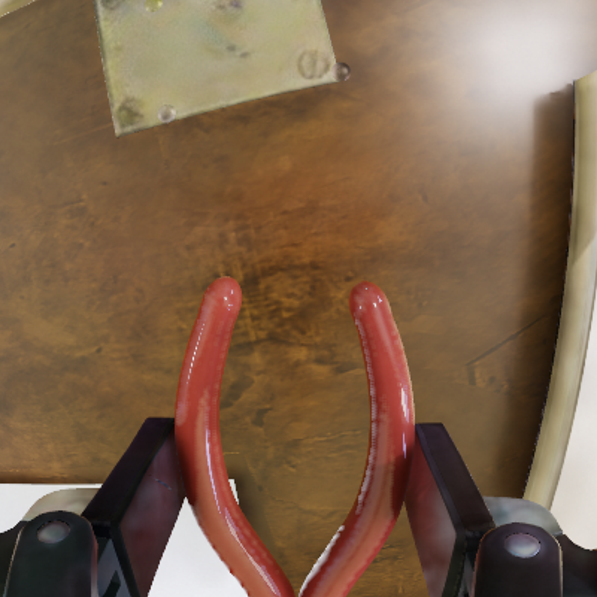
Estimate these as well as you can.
How much distance separates the camera from the red pliers near column 218, row 517 (m)? Round it.
It's about 0.09 m away.
Determine whether the point at column 263, row 115 is located at a distance greater than 0.2 m from the camera. (yes/no)
no
What's the depth to the point at column 215, row 167 (m)? Round it.
It's roughly 0.16 m from the lens.
Depth of the point at column 572, row 114 from the viewer (m)? Round it.
Its depth is about 0.15 m.
Depth to the point at column 72, row 497, please. Answer in m. Round it.
The point at column 72, row 497 sits about 0.07 m away.
The point at column 441, row 469 — depth (m)? Round it.
Estimated at 0.08 m.
How far away from the viewer does the point at column 569, row 220 sit (m)? Round it.
Roughly 0.16 m.
how far away is the point at column 191, row 272 from the camera in this shot
Answer in m. Round it.
The depth is 0.17 m.
